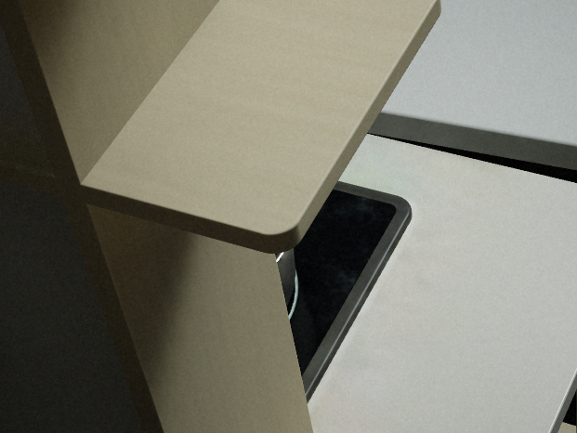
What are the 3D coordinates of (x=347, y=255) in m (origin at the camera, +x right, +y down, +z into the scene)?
(0.031, 0.020, 0.802)

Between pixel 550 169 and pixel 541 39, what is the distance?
54.5 centimetres

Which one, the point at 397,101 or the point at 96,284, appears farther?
the point at 397,101

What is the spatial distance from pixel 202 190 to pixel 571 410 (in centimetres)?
98.4

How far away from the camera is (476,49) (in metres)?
1.08

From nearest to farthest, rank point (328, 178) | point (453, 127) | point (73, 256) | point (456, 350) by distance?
point (328, 178), point (73, 256), point (456, 350), point (453, 127)

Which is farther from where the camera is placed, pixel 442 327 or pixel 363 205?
pixel 363 205

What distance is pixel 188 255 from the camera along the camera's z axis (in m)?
0.56

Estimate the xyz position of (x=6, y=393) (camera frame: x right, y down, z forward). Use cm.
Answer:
(-12.1, 7.6, 66.3)

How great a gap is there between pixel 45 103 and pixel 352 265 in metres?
0.36

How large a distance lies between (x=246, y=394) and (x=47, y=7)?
0.24m

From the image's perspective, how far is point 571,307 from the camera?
764mm

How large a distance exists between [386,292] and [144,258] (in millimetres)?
275

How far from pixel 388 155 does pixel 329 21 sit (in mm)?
339

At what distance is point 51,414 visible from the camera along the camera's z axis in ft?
2.16

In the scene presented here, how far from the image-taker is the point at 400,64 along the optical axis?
0.50m

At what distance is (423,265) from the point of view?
796 millimetres

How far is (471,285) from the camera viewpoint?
0.78 m

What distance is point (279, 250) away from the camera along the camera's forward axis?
46.0 cm

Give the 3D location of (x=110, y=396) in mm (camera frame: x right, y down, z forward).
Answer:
(-72, 72, 620)

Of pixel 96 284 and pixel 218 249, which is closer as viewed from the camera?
pixel 96 284

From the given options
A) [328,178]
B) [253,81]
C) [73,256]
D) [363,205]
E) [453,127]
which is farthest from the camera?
[453,127]

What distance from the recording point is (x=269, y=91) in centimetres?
49.9
